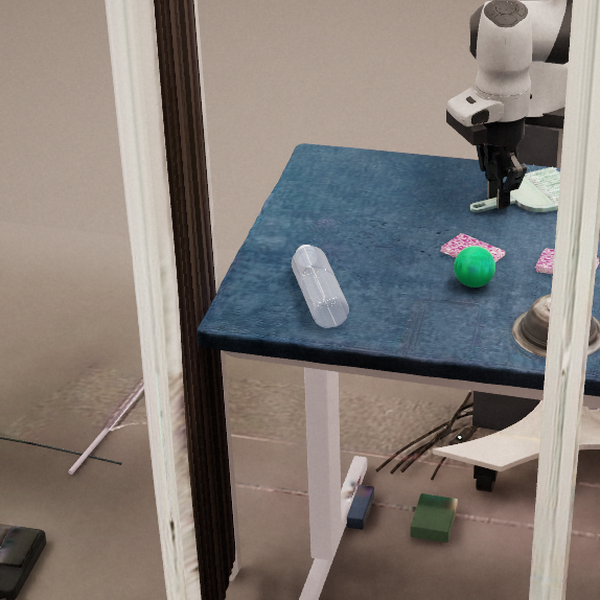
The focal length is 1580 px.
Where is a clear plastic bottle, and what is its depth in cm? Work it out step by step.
Pixel: (314, 287)
Endpoints: (303, 294), (336, 279)
Size in the image = sqrt((336 - 303)^2 + (294 - 279)^2) = 36 px
Real size: about 5.5 cm
Distance from the camera = focal length * real size / size in the image = 1580 * 5.5 / 36 = 241.4 cm
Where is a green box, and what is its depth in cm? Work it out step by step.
Pixel: (439, 523)
Endpoints: (415, 512), (453, 523)
Size in the image = sqrt((453 - 415)^2 + (523 - 512)^2) = 40 px
Real size: about 7.8 cm
Distance from the camera = focal length * real size / size in the image = 1580 * 7.8 / 40 = 308.1 cm
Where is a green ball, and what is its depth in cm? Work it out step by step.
Pixel: (477, 269)
Endpoints: (453, 266), (495, 266)
Size in the image = 495 - 453 = 42 px
Real size: about 6.4 cm
Distance from the camera = focal length * real size / size in the image = 1580 * 6.4 / 42 = 240.8 cm
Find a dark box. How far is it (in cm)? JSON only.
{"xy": [356, 514], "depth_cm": 303.1}
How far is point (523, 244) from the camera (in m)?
2.546
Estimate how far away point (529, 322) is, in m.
2.314
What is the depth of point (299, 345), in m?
2.313
